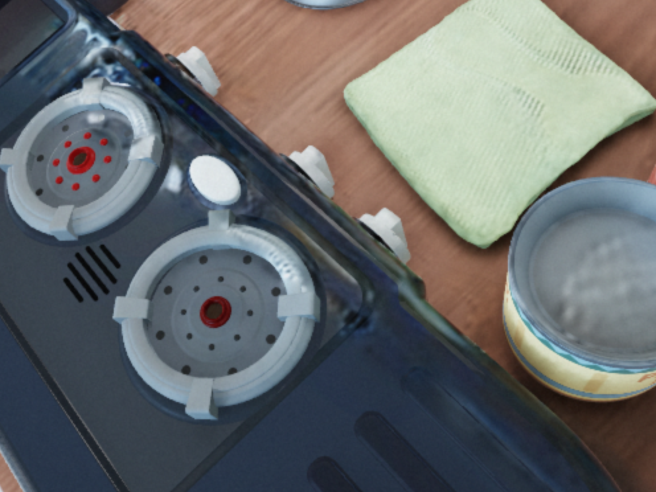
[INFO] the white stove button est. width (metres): 0.017
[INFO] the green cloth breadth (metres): 0.106
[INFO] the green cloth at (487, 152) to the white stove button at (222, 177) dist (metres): 0.121
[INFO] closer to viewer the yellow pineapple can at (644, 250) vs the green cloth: yellow pineapple can
